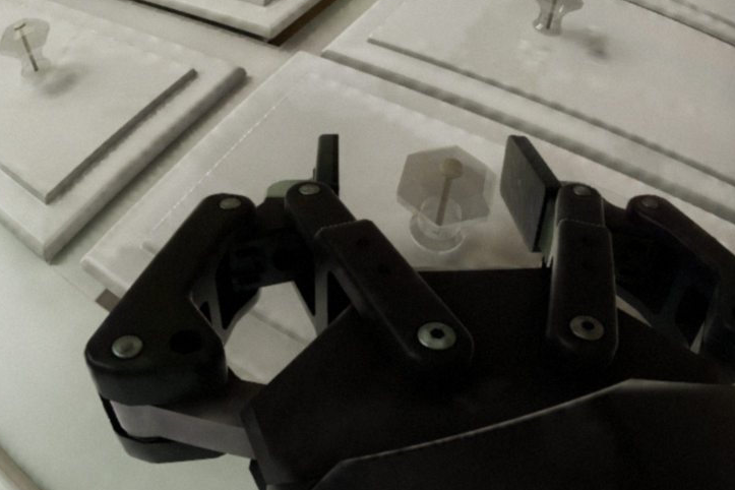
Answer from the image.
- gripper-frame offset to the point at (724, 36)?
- right: 278 millimeters, up: 18 millimeters and forward: 192 millimeters
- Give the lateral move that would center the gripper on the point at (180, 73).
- left: 112 millimeters
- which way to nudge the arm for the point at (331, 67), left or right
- left
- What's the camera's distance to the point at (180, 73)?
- 275 millimeters
